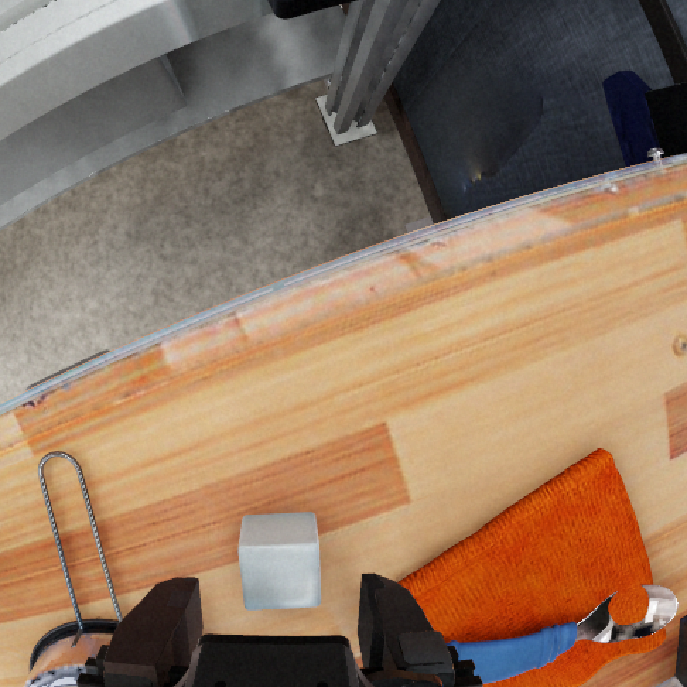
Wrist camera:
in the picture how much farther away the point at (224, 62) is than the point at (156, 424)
297 mm
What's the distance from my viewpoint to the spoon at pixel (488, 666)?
164 mm
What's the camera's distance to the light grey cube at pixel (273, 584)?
146 mm
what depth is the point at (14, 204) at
449 mm
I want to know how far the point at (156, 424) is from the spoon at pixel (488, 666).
150 mm
